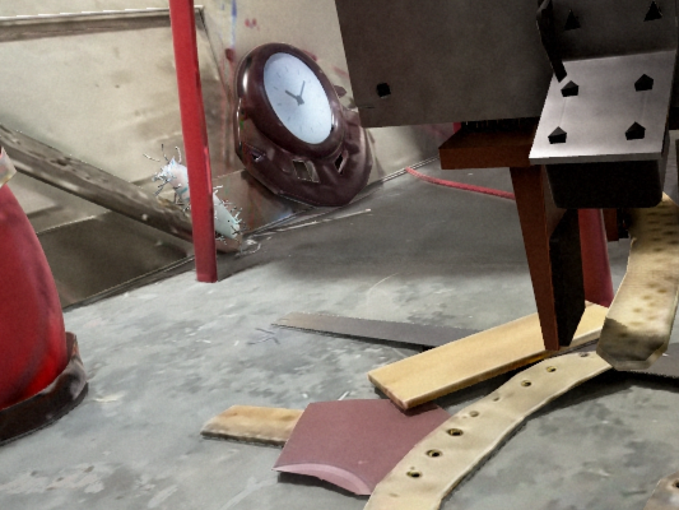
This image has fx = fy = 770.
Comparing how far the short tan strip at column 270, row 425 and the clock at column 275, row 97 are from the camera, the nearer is the short tan strip.
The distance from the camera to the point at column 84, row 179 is 92.5 centimetres.
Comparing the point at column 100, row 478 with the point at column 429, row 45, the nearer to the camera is the point at column 429, row 45.
